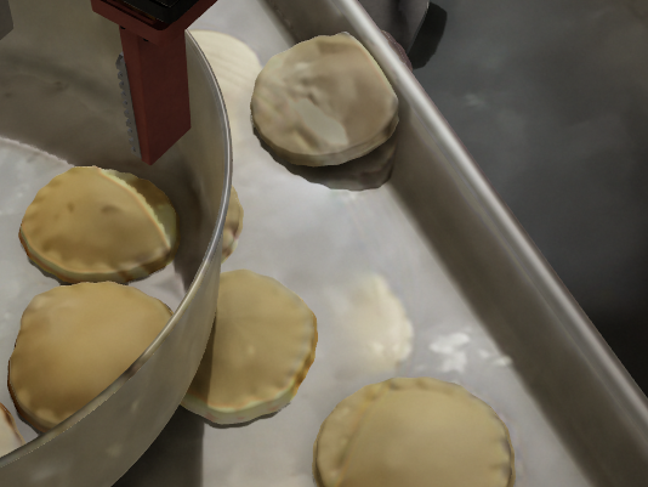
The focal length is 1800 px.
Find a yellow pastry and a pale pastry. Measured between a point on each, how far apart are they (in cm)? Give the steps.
Yellow pastry: pixel (56, 227), depth ≈ 60.3 cm
Pale pastry: pixel (342, 85), depth ≈ 63.1 cm
Offset across the image ≈ 11.1 cm
Depth offset = 63.1 − 60.3 = 2.8 cm
Total distance = √(offset across the image² + depth offset²) = √(11.1² + 2.8²) = 11.4 cm
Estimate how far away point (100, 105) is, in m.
0.650
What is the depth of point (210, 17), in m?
0.690
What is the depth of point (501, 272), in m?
0.577
